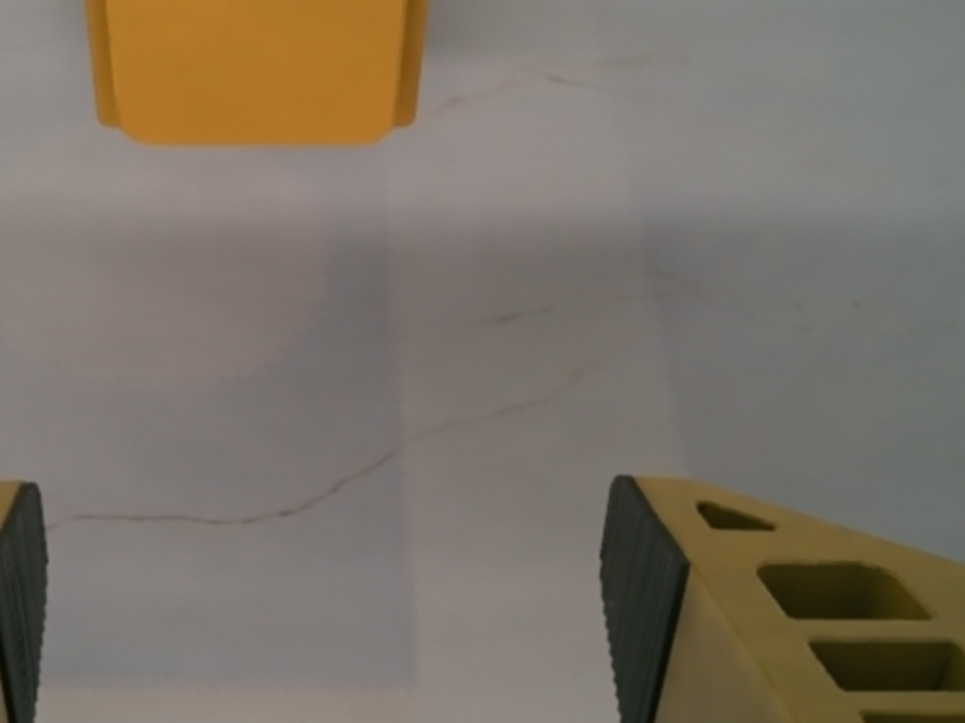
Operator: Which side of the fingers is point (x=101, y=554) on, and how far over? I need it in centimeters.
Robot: 3.7 left
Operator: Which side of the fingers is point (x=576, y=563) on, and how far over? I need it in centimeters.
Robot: 5.4 right
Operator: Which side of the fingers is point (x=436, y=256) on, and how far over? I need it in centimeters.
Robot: 1.9 right
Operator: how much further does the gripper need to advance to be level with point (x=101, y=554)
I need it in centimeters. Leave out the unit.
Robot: 10.5
